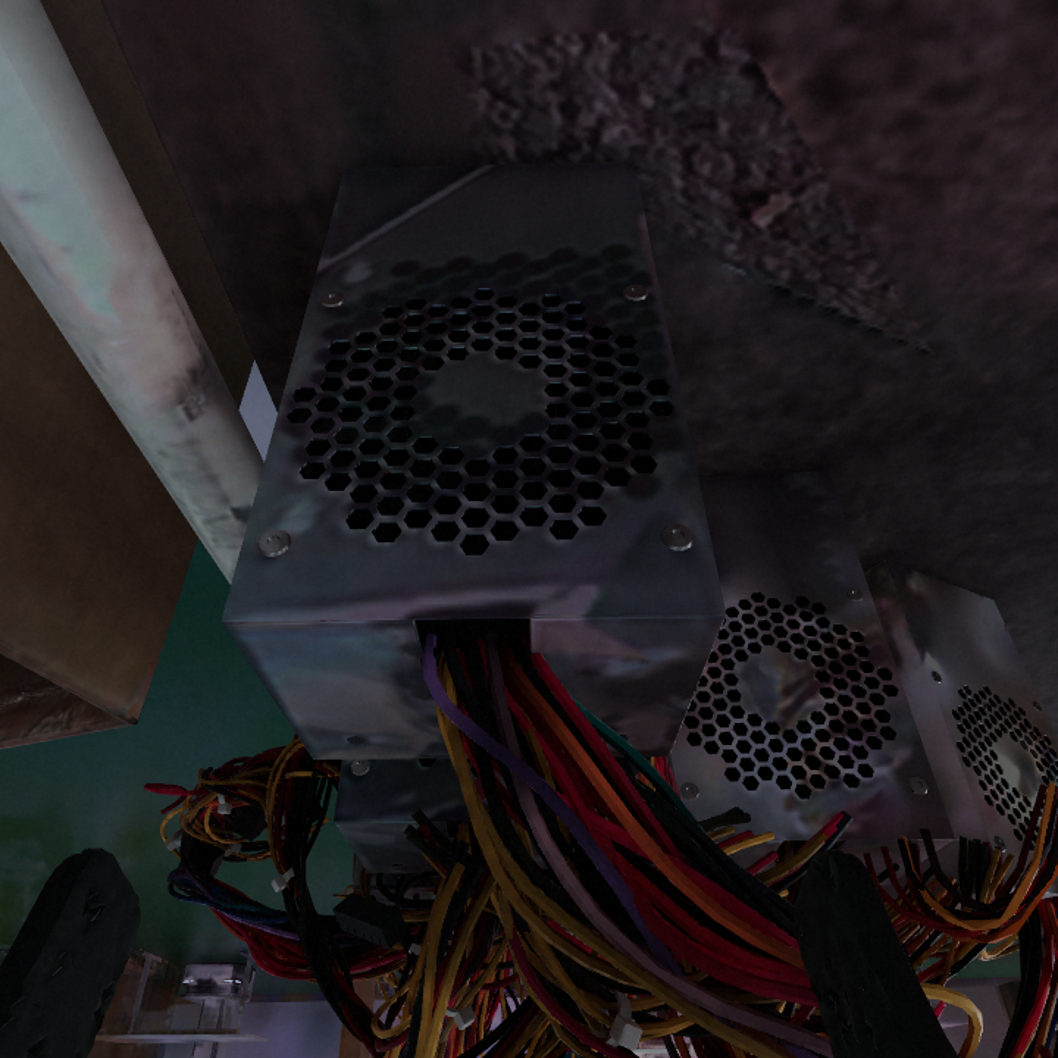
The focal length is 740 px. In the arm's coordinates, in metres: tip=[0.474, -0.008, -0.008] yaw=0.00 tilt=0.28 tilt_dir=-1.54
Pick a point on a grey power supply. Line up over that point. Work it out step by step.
Grey power supply: at (454, 457)
Spot straight below the gripper: (471, 717)
Gap right in the image ≈ -0.004 m
Gap up in the image ≈ 0.011 m
Image right, in the arm's axes = (cos(yaw), sin(yaw)) = (cos(0.00), sin(0.00)) = (1.000, 0.000)
Image up, in the arm's axes = (-sin(yaw), cos(yaw)) = (0.000, 1.000)
Move = gap right * image right + gap up * image up = -0.004 * (1.000, 0.000) + 0.011 * (0.000, 1.000) = (-0.004, 0.011) m
New position = tip + move = (0.474, -0.008) + (-0.004, 0.011) = (0.470, 0.003) m
Distance to move = sqrt((-0.004)^2 + 0.011^2) = 0.012 m
Lined up before the move (within 0.02 m)? 0.012 < 0.02, so yes
